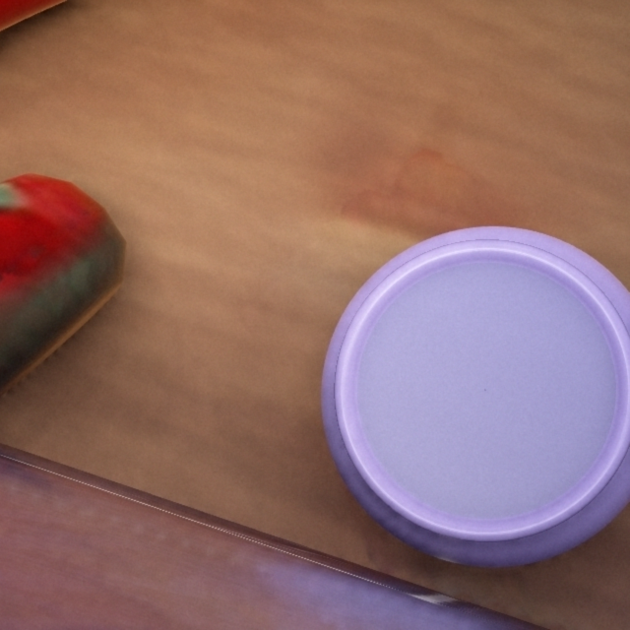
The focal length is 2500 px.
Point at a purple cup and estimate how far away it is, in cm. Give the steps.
Position in the image: (445, 378)
Edges: (475, 227), (475, 566)
Apparent span = 566 - 227 = 339 px
True span ~ 4.6 cm
Depth = focal length * true span / apparent span = 2500 * 4.6 / 339 = 33.9 cm
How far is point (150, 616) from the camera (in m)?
0.158
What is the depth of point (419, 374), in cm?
33.4
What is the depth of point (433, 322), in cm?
33.4
